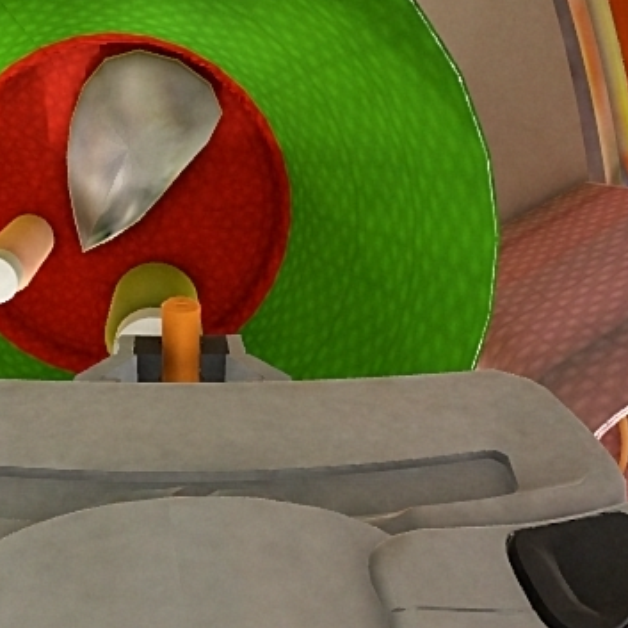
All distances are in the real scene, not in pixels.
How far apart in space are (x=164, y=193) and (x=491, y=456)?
297 mm

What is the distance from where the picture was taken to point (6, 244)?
286 mm

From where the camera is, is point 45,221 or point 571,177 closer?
point 45,221

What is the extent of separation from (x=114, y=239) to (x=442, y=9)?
0.285 m

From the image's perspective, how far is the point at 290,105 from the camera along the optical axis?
0.311 m

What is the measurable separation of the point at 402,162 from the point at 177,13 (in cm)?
14.4

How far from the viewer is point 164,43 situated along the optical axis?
1.030ft

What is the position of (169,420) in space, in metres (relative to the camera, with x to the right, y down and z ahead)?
(-0.032, 0.025, 0.128)

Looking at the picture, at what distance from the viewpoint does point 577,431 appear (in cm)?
12.9

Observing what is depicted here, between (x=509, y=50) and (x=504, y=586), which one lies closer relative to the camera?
(x=504, y=586)

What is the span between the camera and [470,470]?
0.414ft

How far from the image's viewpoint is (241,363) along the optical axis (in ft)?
0.571

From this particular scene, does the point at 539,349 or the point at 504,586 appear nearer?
the point at 504,586

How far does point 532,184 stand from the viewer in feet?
1.435

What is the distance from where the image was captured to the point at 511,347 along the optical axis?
29.2 centimetres

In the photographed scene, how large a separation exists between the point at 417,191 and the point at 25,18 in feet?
0.736

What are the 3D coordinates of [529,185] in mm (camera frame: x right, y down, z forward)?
(176, -96, 437)

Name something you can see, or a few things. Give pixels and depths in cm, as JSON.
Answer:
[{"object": "pink bottle", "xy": [38, 242], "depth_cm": 31.7}]
